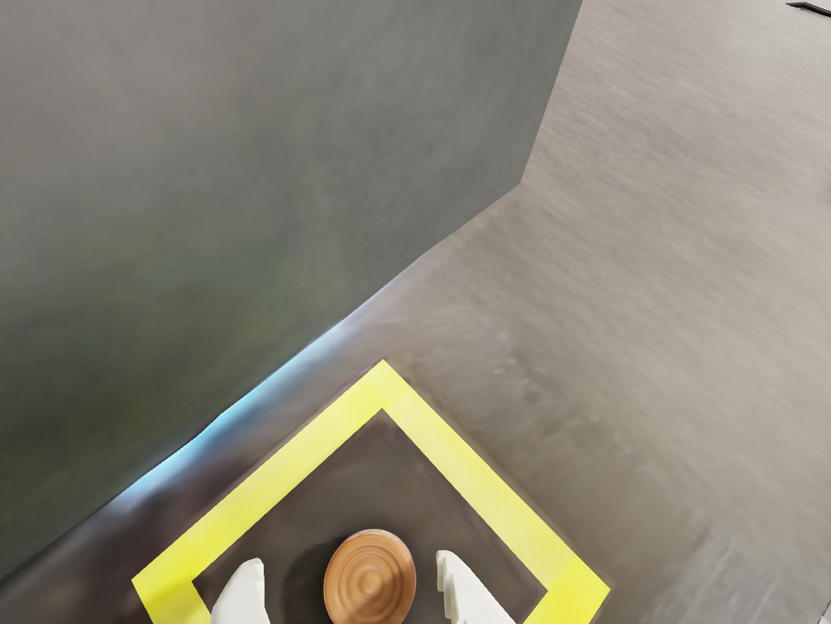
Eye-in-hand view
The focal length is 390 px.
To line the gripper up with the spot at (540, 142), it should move 8.7 cm right and 19.5 cm up.
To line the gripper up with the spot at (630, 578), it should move 9.1 cm right and 1.7 cm down.
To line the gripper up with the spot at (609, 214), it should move 12.0 cm right and 14.3 cm up.
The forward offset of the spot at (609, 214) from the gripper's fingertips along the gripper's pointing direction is 9.2 cm.
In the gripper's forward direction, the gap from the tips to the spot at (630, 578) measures 1.3 cm.
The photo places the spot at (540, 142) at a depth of 25.6 cm.
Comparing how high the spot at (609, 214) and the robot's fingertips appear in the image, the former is higher.
